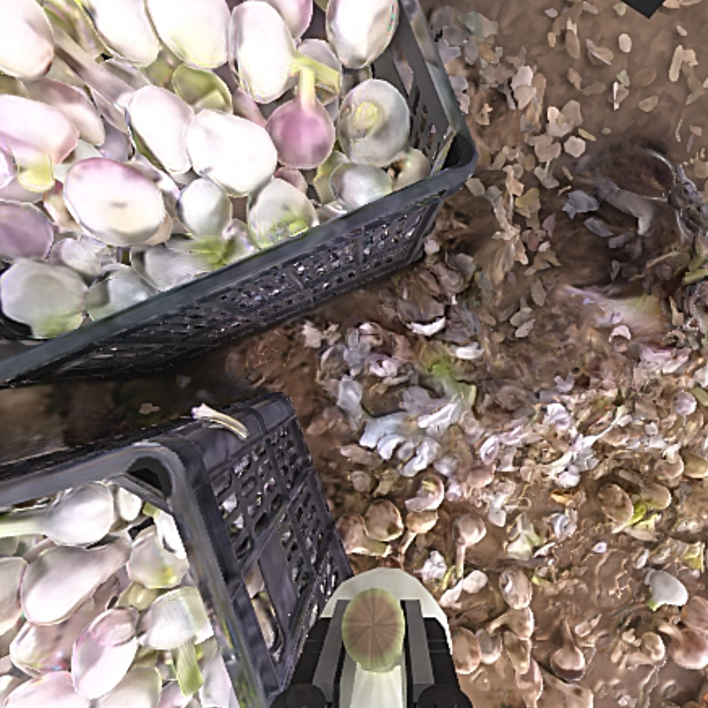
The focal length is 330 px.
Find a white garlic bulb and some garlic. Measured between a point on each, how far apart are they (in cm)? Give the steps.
White garlic bulb: pixel (255, 26), depth ≈ 23.0 cm
Garlic: pixel (251, 151), depth ≈ 24.5 cm
Difference across the image ≈ 7.8 cm
Depth difference = 24.5 − 23.0 = 1.5 cm
Distance = √(difference across the image² + depth difference²) = √(7.8² + 1.5²) = 7.9 cm
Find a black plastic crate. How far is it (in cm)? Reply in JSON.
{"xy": [190, 459], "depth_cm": 19.9}
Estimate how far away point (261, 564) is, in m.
0.250
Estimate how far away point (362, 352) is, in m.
0.470
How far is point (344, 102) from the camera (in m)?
0.281
